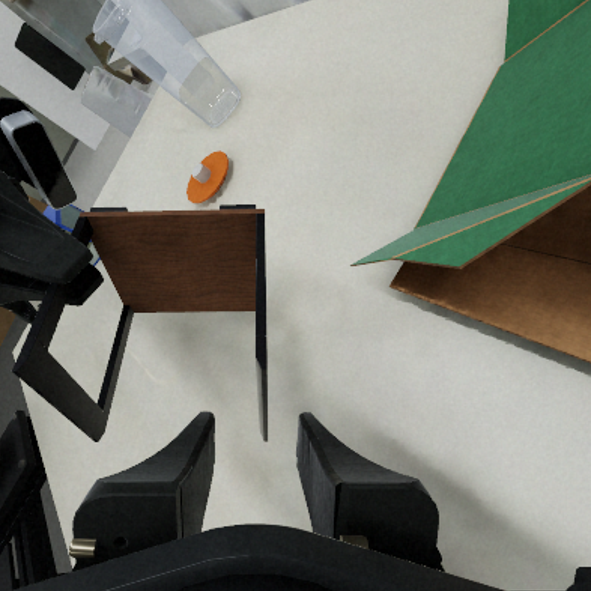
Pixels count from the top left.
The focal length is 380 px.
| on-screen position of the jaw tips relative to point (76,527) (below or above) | above |
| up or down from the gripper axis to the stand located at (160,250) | up |
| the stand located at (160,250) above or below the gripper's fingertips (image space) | above |
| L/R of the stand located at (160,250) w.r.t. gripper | left |
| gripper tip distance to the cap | 36 cm |
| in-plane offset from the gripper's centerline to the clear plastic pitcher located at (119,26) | left by 14 cm, up by 29 cm |
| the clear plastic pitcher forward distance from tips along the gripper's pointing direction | 30 cm |
